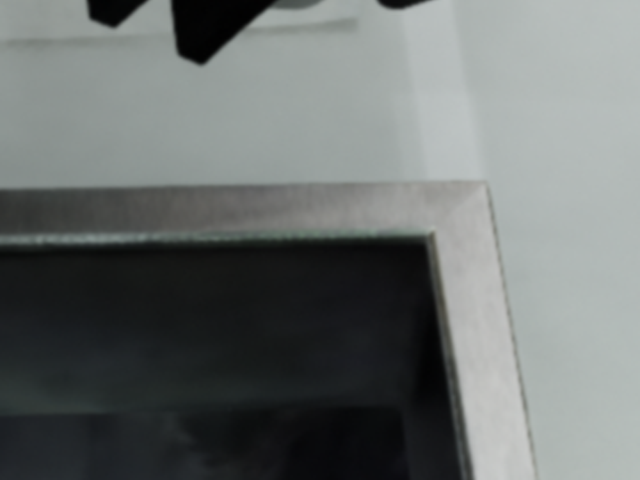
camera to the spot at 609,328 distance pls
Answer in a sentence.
Seen from the camera, the spot at 609,328 lies at a depth of 79.5 cm.
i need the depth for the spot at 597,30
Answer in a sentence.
The spot at 597,30 has a depth from the camera of 86.4 cm.
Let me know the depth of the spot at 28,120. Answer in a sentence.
The spot at 28,120 has a depth from the camera of 82.4 cm.
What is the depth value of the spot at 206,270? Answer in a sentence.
Relative to the camera, the spot at 206,270 sits at a depth of 81.3 cm.
